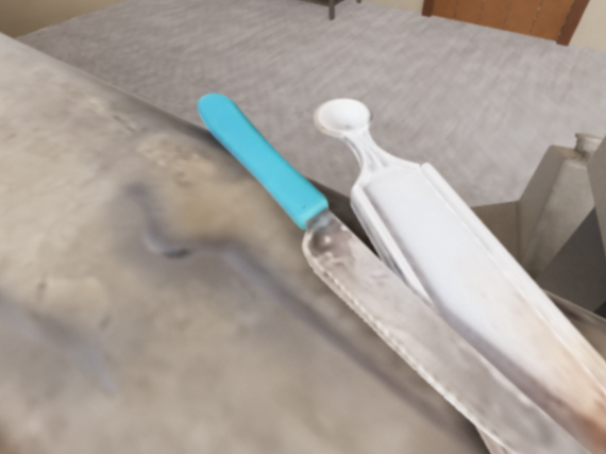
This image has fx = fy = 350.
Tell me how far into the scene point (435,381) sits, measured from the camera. ~89 millimeters
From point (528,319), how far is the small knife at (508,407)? ~28 millimeters
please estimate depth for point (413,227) ~120 millimeters
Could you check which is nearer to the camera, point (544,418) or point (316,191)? Point (544,418)
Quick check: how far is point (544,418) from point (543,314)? ~29 millimeters
